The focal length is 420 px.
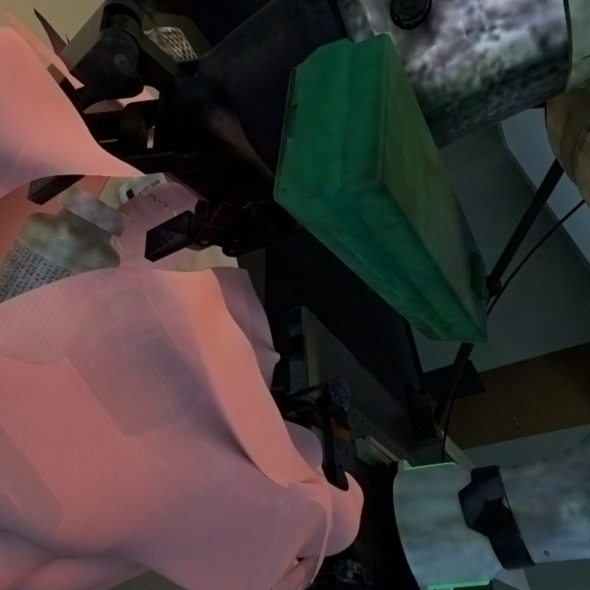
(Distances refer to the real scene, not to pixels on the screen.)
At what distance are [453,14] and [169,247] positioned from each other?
0.613 feet

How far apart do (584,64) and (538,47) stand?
0.02 meters

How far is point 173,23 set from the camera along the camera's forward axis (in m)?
1.39

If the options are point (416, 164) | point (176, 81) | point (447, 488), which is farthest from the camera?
point (447, 488)

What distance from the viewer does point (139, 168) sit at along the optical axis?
180 millimetres

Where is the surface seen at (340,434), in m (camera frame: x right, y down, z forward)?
(0.060, 0.192, 0.588)

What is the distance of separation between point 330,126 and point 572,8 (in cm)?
8.4

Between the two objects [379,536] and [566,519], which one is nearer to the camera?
[566,519]

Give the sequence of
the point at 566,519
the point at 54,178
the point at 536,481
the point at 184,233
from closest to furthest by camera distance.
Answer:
the point at 54,178
the point at 184,233
the point at 566,519
the point at 536,481

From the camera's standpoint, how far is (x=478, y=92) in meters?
0.13

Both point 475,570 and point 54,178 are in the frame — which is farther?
point 475,570

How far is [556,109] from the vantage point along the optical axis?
0.634 ft

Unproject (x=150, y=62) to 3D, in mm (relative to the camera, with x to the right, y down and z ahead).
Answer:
(-54, -87, 150)

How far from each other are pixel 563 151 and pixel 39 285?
0.27m

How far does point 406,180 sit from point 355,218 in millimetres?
14

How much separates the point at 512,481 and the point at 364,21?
0.58 meters

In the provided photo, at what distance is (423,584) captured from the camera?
1.812 ft

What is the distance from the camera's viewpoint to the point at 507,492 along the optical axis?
535 millimetres

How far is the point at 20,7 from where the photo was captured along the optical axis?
0.36 meters

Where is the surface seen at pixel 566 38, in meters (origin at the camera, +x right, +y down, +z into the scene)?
(0.076, -0.073, 0.119)

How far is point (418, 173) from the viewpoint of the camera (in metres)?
0.10

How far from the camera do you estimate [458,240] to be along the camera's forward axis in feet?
0.45

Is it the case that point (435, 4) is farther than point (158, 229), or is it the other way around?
point (158, 229)
